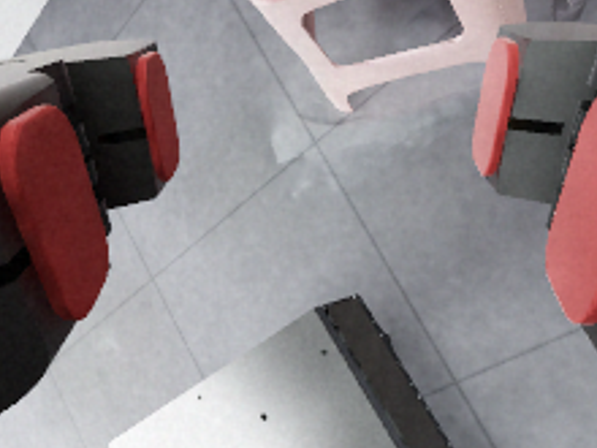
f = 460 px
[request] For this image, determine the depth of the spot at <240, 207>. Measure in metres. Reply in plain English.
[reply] Its depth is about 1.168 m.
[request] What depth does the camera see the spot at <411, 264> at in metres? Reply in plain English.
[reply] It's 0.970 m away.
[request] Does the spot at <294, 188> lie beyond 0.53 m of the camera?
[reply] Yes.
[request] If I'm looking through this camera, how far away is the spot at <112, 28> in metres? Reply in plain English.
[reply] I'd say 1.371 m.
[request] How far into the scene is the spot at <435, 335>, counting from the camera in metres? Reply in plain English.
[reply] Maybe 0.939 m.
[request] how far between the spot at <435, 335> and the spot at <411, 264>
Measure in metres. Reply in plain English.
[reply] Roughly 0.156 m in a straight line.
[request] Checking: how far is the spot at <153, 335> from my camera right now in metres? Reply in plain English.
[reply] It's about 1.290 m away.
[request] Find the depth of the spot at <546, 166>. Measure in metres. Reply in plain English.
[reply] 0.125 m.
